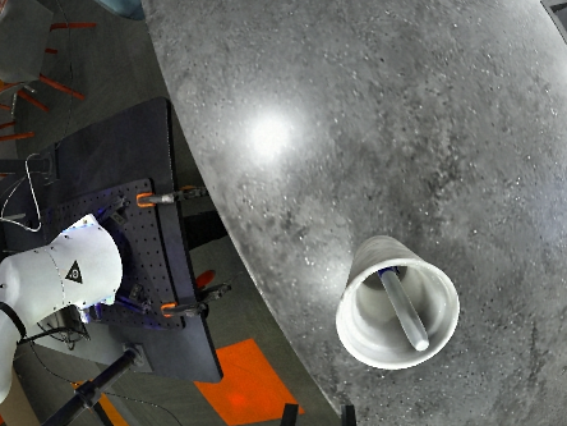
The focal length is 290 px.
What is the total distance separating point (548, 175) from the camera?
0.258 meters

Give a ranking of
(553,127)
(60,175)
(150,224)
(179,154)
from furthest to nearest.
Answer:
(179,154), (60,175), (150,224), (553,127)

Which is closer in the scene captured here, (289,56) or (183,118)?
(289,56)

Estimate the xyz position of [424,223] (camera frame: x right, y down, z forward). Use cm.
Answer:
(16.3, 1.2, 30.8)

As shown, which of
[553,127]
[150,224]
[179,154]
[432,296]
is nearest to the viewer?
[432,296]

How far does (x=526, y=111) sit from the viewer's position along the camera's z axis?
0.257m

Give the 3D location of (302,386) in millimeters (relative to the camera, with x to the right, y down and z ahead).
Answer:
(75, 997, 1460)

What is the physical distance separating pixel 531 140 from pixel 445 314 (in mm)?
265

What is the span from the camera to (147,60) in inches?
56.87

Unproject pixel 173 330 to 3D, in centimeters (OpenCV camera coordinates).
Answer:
(-24.1, 24.5, 55.4)

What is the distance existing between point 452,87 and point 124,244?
0.628m

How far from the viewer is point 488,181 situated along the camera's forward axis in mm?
282

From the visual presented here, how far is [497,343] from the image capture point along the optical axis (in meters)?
0.298

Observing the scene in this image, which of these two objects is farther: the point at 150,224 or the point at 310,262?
the point at 150,224

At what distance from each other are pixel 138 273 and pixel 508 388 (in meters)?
0.711

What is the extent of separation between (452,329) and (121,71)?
2.012 m

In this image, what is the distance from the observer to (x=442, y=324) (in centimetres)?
18.7

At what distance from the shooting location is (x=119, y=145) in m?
0.533

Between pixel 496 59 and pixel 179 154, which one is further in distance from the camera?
pixel 179 154

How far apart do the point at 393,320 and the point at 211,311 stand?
1.447 meters

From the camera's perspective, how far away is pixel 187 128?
362 millimetres

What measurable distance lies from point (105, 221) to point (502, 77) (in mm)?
728

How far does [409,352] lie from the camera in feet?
0.642
